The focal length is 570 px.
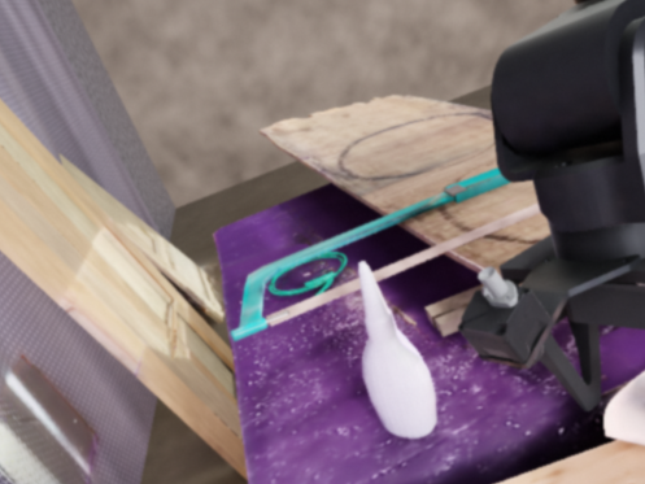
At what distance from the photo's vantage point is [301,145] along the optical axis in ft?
2.525

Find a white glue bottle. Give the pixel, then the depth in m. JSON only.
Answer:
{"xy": [391, 389], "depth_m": 0.348}

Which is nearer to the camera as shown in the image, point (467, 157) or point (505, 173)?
point (505, 173)

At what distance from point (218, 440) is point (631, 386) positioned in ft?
2.914

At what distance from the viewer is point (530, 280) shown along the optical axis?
264 mm

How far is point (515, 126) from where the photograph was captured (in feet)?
0.891

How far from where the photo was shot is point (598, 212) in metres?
0.248

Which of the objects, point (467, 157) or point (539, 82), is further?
point (467, 157)

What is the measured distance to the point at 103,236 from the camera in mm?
1239

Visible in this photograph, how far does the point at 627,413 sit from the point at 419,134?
450mm

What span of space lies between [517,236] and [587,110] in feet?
0.637

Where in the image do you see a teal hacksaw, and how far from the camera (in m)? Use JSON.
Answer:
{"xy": [252, 322], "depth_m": 0.399}

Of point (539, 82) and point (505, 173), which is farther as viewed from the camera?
point (505, 173)

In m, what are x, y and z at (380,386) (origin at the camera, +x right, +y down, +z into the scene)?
(0.037, 0.091, 0.351)

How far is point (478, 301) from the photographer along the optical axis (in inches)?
9.39

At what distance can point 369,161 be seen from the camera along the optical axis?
651 millimetres

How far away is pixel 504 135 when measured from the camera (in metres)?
0.280

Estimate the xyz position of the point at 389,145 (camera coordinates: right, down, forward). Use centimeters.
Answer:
(8.2, -11.4, 68.3)

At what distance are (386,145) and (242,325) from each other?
0.358 metres
